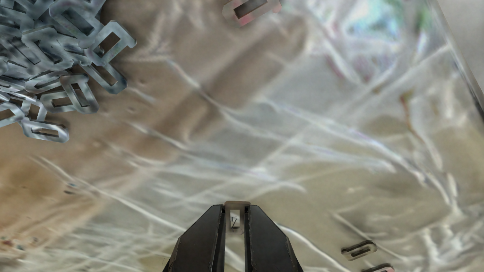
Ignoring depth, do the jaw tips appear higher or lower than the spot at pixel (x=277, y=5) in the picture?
In the picture, the jaw tips appear lower than the spot at pixel (x=277, y=5).
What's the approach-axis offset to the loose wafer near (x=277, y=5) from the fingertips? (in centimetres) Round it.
It's 1 cm.
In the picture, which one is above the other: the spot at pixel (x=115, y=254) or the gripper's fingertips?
The gripper's fingertips appear above the spot at pixel (x=115, y=254) in the picture.
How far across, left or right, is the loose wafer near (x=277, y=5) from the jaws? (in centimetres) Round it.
Something like 1 cm to the right.
